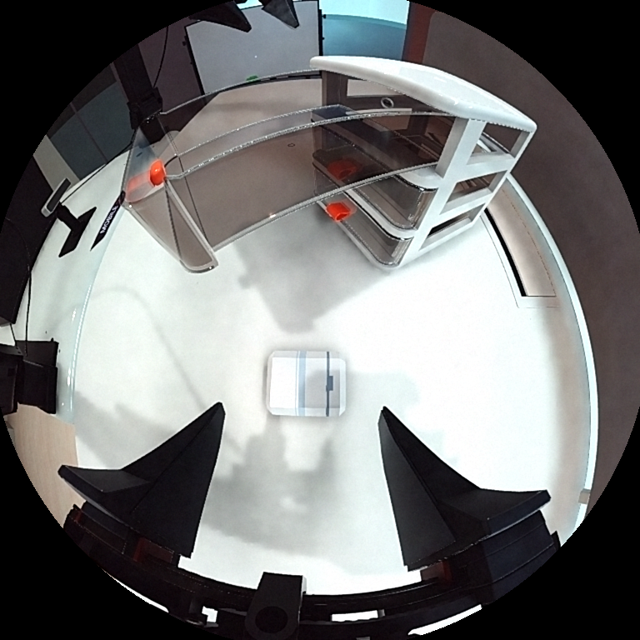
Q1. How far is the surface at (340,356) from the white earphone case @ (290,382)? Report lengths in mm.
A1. Roughly 38 mm in a straight line.

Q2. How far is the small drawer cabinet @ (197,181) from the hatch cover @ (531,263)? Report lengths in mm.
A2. Roughly 357 mm in a straight line.

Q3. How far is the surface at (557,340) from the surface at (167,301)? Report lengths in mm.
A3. Roughly 454 mm in a straight line.

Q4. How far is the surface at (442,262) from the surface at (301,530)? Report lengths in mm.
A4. Roughly 277 mm in a straight line.

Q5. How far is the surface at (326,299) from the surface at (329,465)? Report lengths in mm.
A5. Roughly 133 mm in a straight line.

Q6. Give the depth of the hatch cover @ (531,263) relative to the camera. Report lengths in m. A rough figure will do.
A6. Estimated at 0.21 m.

